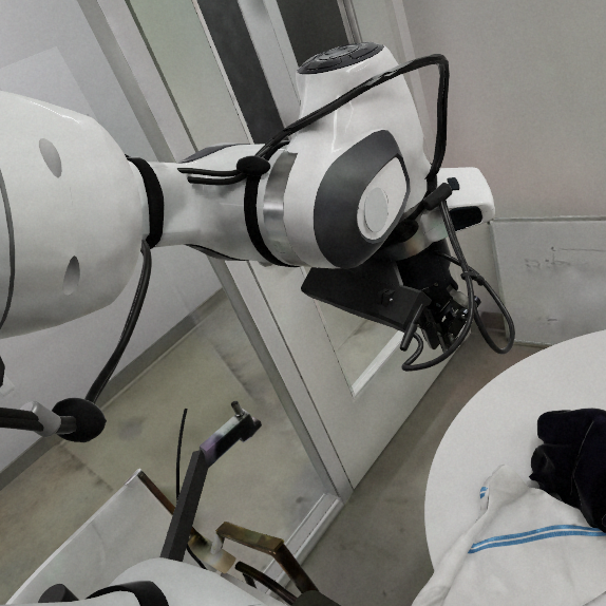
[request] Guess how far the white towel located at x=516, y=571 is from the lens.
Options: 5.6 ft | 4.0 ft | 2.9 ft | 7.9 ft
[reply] 2.9 ft
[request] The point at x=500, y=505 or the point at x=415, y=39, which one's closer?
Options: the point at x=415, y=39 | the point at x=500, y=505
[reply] the point at x=500, y=505
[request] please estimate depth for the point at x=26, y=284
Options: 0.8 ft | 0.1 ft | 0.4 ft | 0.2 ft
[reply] 0.8 ft
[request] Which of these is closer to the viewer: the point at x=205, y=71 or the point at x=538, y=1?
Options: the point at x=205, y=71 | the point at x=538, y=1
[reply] the point at x=205, y=71
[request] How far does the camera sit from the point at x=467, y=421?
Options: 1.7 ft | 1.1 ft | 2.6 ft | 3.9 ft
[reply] 3.9 ft
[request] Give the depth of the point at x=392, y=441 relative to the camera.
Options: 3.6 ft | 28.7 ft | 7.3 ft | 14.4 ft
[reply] 7.3 ft
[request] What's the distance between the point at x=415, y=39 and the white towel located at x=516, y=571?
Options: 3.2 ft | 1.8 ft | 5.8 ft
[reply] 5.8 ft
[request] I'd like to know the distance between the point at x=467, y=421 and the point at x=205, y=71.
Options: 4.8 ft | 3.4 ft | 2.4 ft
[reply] 3.4 ft
